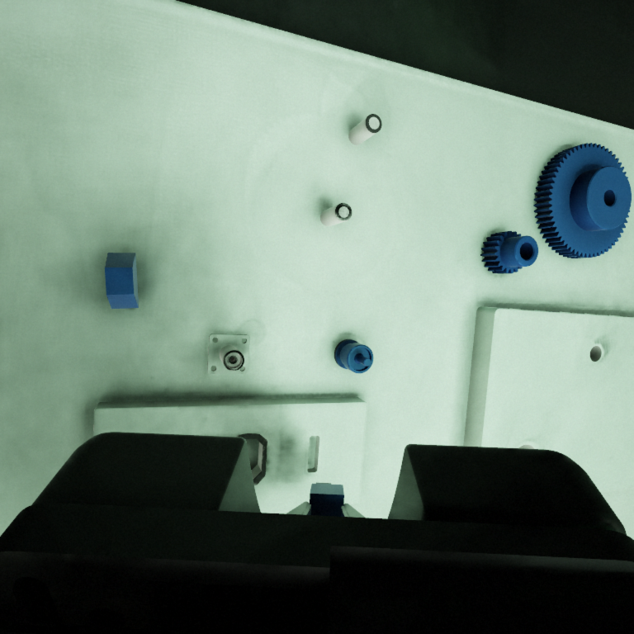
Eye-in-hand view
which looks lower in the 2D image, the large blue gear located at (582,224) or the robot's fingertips In the 2D image, the robot's fingertips appear lower than the large blue gear located at (582,224).
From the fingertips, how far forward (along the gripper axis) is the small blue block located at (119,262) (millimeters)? 32 millimeters.
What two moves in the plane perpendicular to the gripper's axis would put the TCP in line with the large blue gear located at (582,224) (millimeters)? Move the gripper 136 millimeters to the right and 76 millimeters up.
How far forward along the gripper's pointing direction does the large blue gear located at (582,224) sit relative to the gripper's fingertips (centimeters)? About 12.9 centimeters along the axis.
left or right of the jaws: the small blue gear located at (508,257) Hmm, right.
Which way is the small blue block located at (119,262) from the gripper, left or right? Confirmed: left.
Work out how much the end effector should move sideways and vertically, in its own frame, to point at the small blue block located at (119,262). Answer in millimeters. To center the small blue block located at (119,262) on the tool axis, the gripper moves 74 millimeters to the left and 82 millimeters up.
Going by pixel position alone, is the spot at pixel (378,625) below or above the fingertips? In the picture, the spot at pixel (378,625) is below the fingertips.
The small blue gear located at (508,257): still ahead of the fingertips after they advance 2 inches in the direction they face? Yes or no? yes
